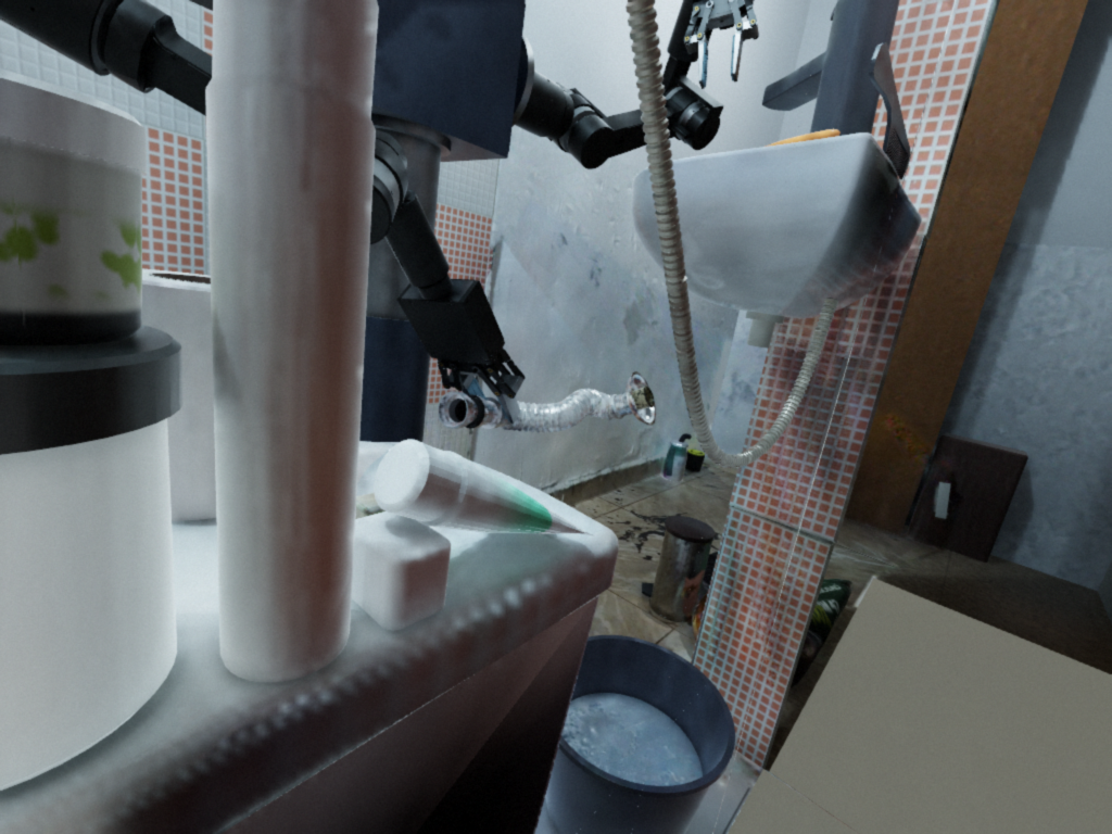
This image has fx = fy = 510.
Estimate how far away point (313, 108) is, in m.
0.135
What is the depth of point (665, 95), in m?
1.095
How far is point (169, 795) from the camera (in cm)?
14.6
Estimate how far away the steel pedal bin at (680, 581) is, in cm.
157.0
